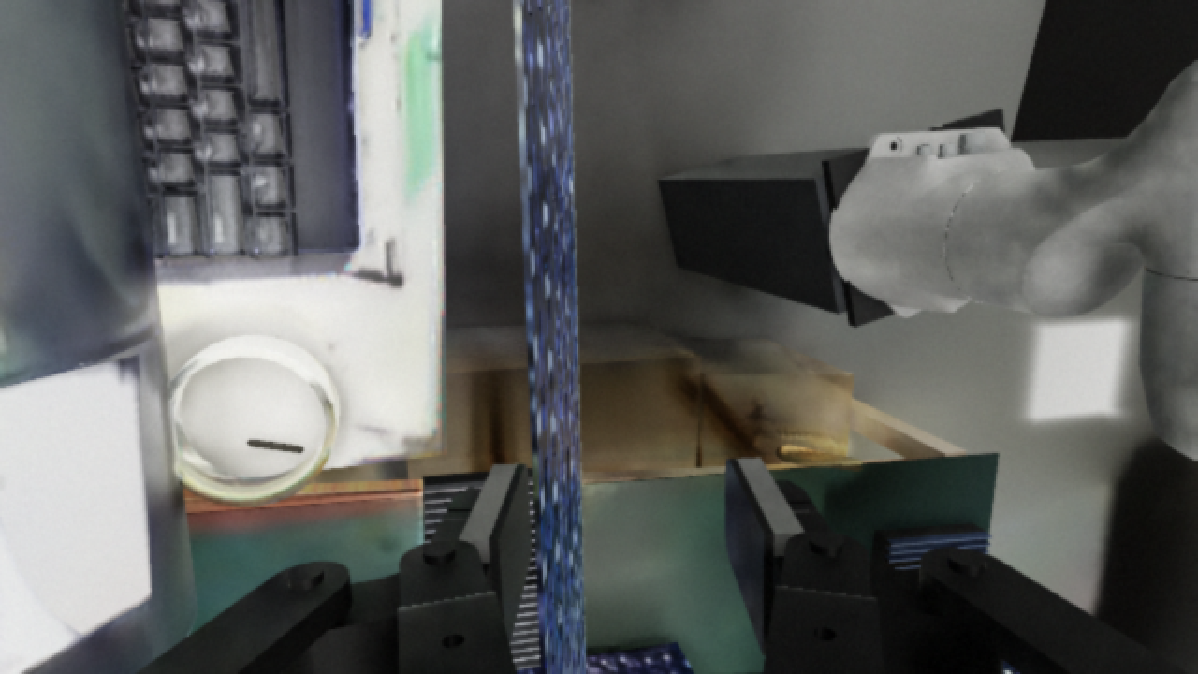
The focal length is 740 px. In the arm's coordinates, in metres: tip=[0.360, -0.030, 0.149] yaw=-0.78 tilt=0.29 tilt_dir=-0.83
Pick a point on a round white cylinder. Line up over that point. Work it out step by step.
Round white cylinder: pixel (225, 487)
Going straight down, the gripper lands at: (555, 415)
Error right in the image ≈ -0.133 m
Error up in the image ≈ -0.078 m
Image right, in the arm's axes = (cos(yaw), sin(yaw)) = (cos(-0.78), sin(-0.78)) = (0.711, -0.703)
Image up, in the arm's axes = (-sin(yaw), cos(yaw)) = (0.703, 0.711)
Move = error right · image right + error up · image up = -0.133 · (0.711, -0.703) + (-0.078) · (0.703, 0.711) = (-0.149, 0.038) m
Goal = tip + move = (0.360, -0.030) + (-0.149, 0.038) = (0.211, 0.008) m
Distance to move = √((-0.149)² + 0.038²) = 0.154 m
Lined up before moving (within 0.02 m)? 0.154 ≥ 0.02, so no
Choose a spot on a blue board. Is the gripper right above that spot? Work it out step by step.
Blue board: pixel (560, 512)
Going straight down, the gripper lands at: (555, 415)
Error right in the image ≈ 0.001 m
Error up in the image ≈ -0.033 m
Image right, in the arm's axes = (cos(yaw), sin(yaw)) = (cos(-0.78), sin(-0.78)) = (0.711, -0.703)
Image up, in the arm's axes = (-sin(yaw), cos(yaw)) = (0.703, 0.711)
Move = error right · image right + error up · image up = 0.001 · (0.711, -0.703) + (-0.033) · (0.703, 0.711) = (-0.022, -0.024) m
Goal = tip + move = (0.360, -0.030) + (-0.022, -0.024) = (0.338, -0.054) m
Distance to move = √((-0.022)² + (-0.024)²) = 0.033 m
Lined up (within 0.02 m)? 0.033 ≥ 0.02, so no
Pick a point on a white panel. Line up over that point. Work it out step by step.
White panel: pixel (98, 487)
Going straight down, the gripper lands at: (555, 415)
Error right in the image ≈ -0.147 m
Error up in the image ≈ -0.031 m
Image right, in the arm's axes = (cos(yaw), sin(yaw)) = (cos(-0.78), sin(-0.78)) = (0.711, -0.703)
Image up, in the arm's axes = (-sin(yaw), cos(yaw)) = (0.703, 0.711)
Move = error right · image right + error up · image up = -0.147 · (0.711, -0.703) + (-0.031) · (0.703, 0.711) = (-0.126, 0.081) m
Goal = tip + move = (0.360, -0.030) + (-0.126, 0.081) = (0.234, 0.051) m
Distance to move = √((-0.126)² + 0.081²) = 0.150 m
Lined up before moving (within 0.02 m)? 0.150 ≥ 0.02, so no
